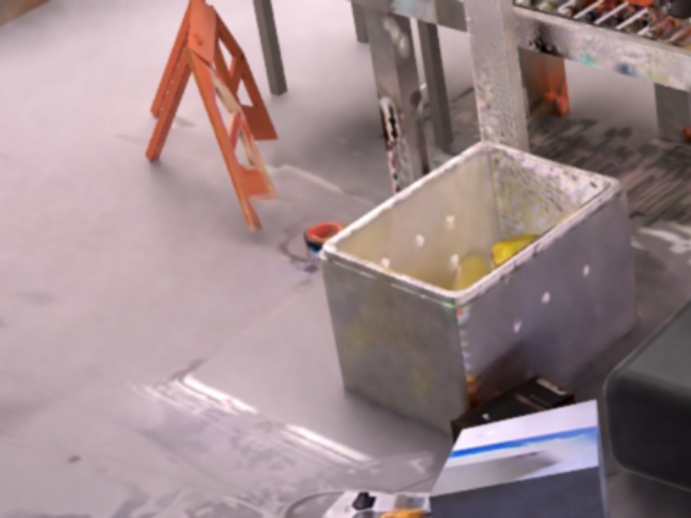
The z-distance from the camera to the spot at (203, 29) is 505 centimeters.
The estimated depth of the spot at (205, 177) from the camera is 526 centimeters.
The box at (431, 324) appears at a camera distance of 413 centimeters.
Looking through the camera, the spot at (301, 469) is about 423 centimeters away.
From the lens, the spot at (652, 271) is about 463 centimeters away.
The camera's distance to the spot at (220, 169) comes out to 529 centimeters.
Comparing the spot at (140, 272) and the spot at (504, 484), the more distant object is the spot at (140, 272).
